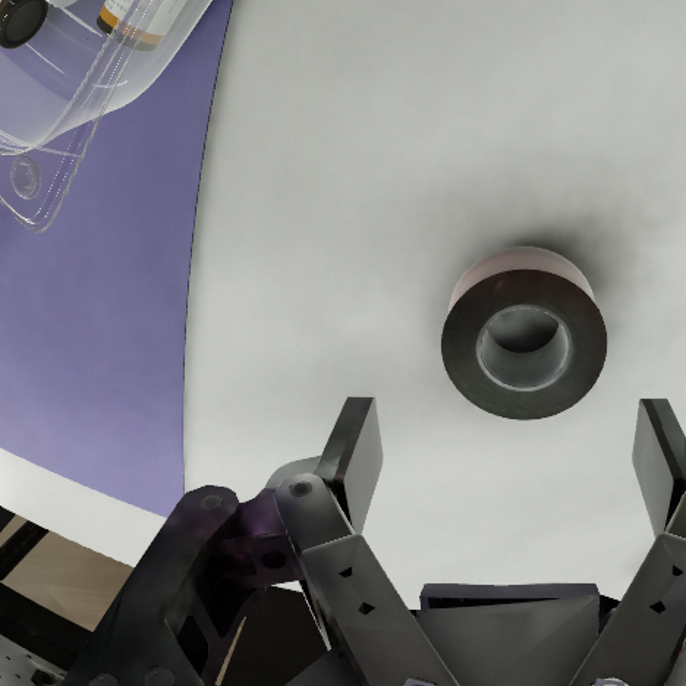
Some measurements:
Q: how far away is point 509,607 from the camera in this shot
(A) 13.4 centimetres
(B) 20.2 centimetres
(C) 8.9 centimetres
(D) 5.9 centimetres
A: C
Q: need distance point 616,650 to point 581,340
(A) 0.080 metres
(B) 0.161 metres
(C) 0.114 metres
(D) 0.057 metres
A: C
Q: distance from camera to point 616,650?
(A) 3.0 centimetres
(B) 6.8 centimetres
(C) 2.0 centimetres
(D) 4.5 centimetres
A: B
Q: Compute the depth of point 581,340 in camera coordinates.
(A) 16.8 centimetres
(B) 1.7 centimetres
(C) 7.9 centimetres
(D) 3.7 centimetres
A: A
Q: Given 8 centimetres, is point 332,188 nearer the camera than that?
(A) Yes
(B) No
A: B
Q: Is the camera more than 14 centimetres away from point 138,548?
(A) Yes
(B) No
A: A
